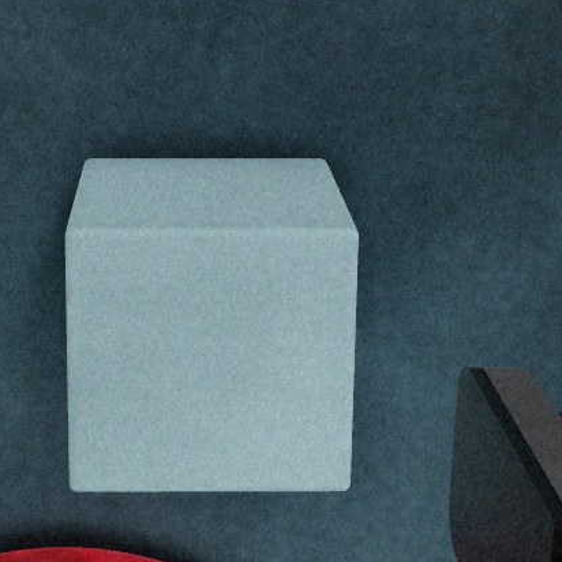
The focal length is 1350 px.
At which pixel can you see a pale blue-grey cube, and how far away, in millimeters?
(242,397), 172 millimeters

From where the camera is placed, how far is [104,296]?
16.7 cm

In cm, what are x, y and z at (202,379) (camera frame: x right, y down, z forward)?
(-1.0, 1.2, 17.1)

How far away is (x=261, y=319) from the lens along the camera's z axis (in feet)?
0.555

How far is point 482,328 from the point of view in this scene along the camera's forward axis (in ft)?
0.695

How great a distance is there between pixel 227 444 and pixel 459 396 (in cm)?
3.4

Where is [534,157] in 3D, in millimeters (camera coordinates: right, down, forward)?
(38, -19, 204)

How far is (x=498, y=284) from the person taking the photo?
0.688ft

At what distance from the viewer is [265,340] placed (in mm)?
170

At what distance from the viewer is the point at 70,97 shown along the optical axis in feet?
0.641

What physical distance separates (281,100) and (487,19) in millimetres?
32

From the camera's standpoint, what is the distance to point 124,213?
17.0 cm

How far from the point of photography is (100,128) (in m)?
0.197
